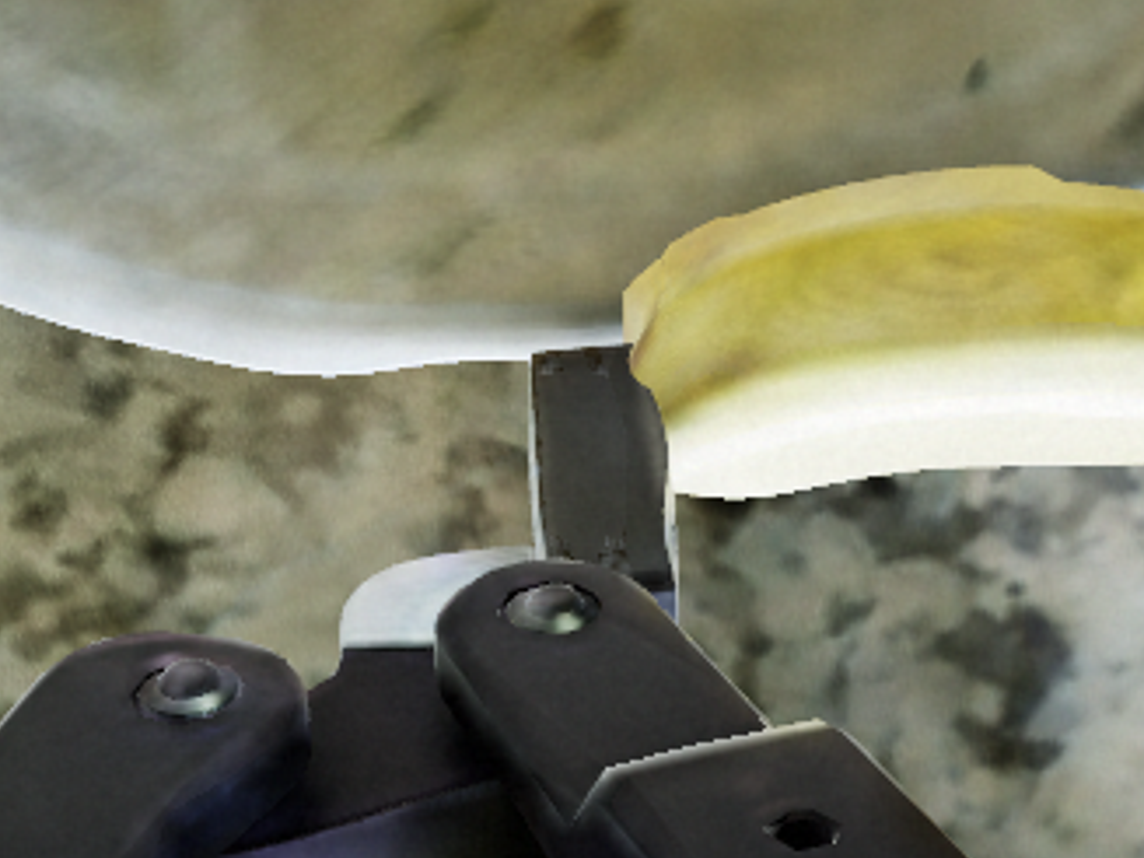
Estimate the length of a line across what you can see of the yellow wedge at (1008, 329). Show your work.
Physical size ~ 2.1 cm
Edge pixels: (995, 168), (1019, 465)
Apparent size = sqrt((1019 - 995)**2 + (465 - 168)**2) = 298 px
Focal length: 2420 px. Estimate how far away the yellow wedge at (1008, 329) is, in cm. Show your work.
Distance from the camera = focal length * physical size / apparent size = 2420 * 2.1 / 298 = 17.1 cm
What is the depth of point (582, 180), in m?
0.193
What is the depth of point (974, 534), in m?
0.263
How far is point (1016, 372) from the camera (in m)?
0.156
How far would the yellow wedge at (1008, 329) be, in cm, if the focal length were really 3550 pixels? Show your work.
Distance from the camera = focal length * physical size / apparent size = 3550 * 2.1 / 298 = 25.0 cm
